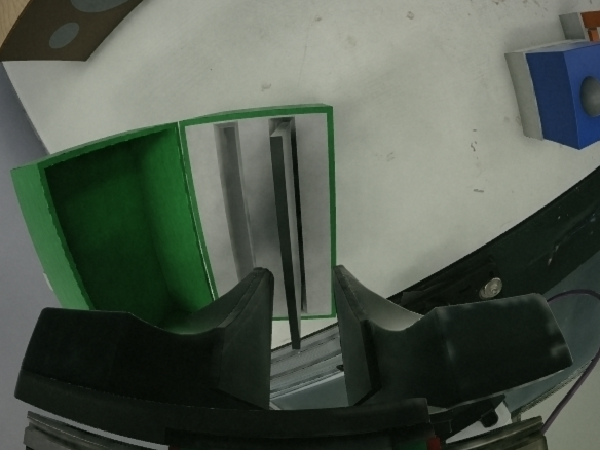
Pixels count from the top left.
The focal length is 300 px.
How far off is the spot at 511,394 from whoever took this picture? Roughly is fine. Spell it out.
forty-two centimetres
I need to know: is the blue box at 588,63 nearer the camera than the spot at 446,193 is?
yes
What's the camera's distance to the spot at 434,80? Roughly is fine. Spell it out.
twenty-two centimetres
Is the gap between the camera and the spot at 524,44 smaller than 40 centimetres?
yes
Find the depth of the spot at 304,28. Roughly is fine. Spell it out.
twenty centimetres
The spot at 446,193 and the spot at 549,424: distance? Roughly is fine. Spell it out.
twenty-four centimetres
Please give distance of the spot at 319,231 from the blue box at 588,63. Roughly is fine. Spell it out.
twenty-five centimetres
